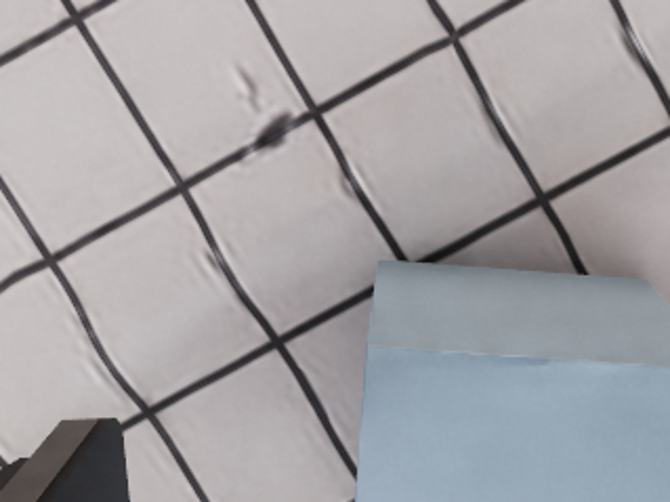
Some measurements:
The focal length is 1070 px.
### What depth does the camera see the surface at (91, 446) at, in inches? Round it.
Around 5 in

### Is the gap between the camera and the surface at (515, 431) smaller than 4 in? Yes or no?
No

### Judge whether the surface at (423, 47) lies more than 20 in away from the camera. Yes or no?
No

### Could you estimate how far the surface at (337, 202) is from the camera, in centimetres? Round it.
Around 27 cm

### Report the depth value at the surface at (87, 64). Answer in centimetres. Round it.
Around 27 cm

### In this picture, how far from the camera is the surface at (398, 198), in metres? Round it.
Around 0.27 m

